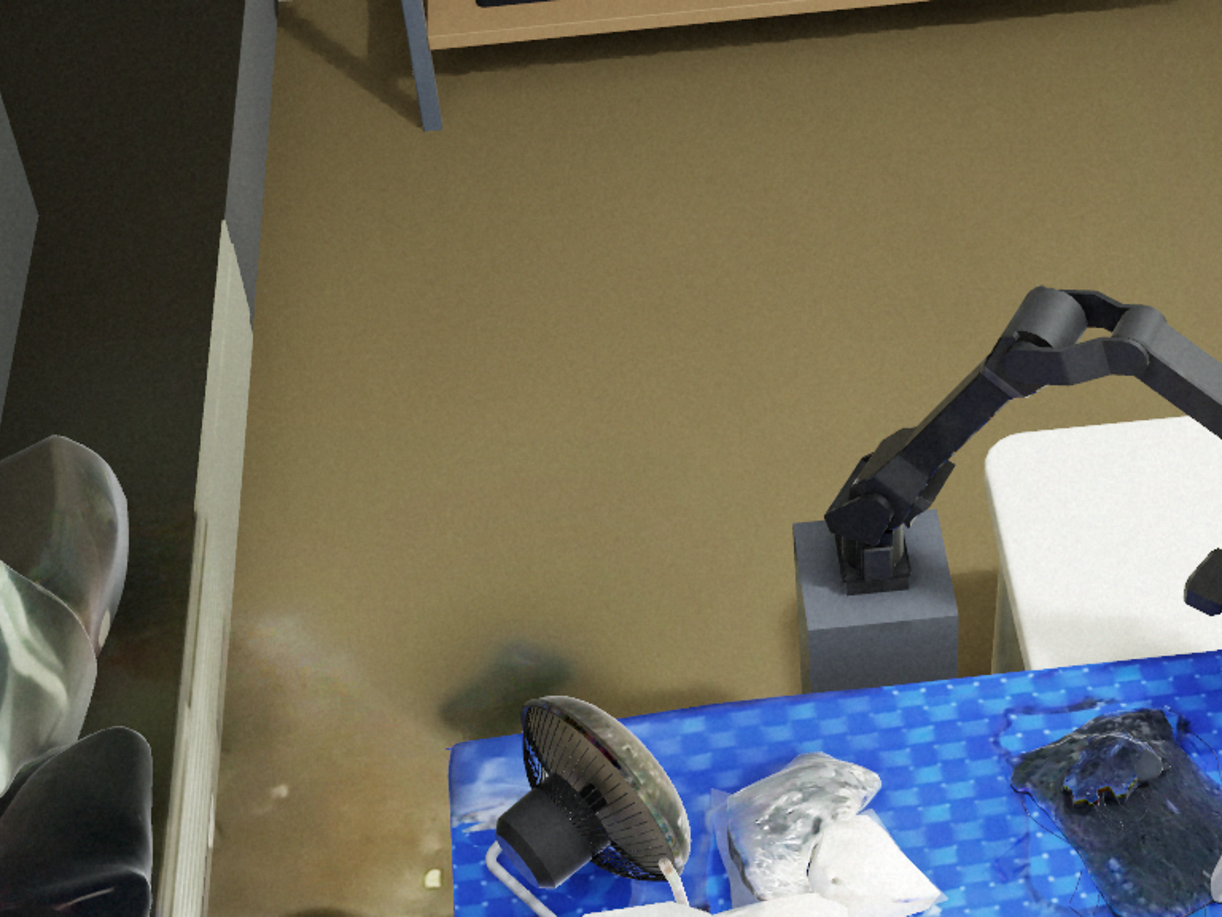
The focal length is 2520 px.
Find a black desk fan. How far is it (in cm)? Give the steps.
Position in the image: (540, 836)
Edges: (512, 806), (682, 806)
Apparent size = 682 − 512 = 170 px
True size ≈ 14.2 cm
Depth = focal length × true size ÷ apparent size = 2520 × 14.2 ÷ 170 = 210.5 cm
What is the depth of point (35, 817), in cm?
241.7
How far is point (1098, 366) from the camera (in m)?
2.036
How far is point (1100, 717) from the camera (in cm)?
222.9
